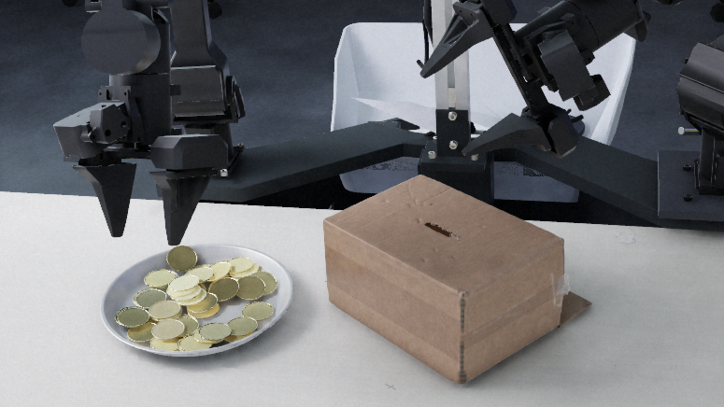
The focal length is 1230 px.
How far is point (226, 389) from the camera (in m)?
1.16
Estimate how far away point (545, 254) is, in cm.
112.9
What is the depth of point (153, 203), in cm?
150.0
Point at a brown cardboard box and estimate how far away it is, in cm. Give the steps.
Pixel: (505, 268)
Opposite edges: (348, 207), (544, 334)
Span in pixels = sqrt((544 - 348)**2 + (334 - 207)**2) = 234 px
Real span ~ 22.5 cm
Depth = focal length * real span / span in pixels = 1230 * 22.5 / 234 = 118.3 cm
